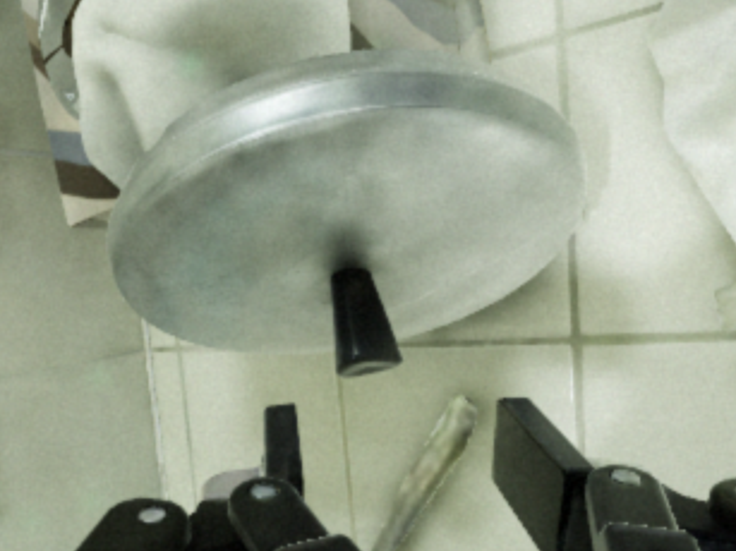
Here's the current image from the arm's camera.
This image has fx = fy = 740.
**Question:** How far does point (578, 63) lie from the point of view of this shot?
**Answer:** Somewhere near 28.9 cm.

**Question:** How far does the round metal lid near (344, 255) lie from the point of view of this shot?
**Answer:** Somewhere near 23.4 cm.

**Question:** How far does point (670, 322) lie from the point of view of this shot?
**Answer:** Somewhere near 27.5 cm.

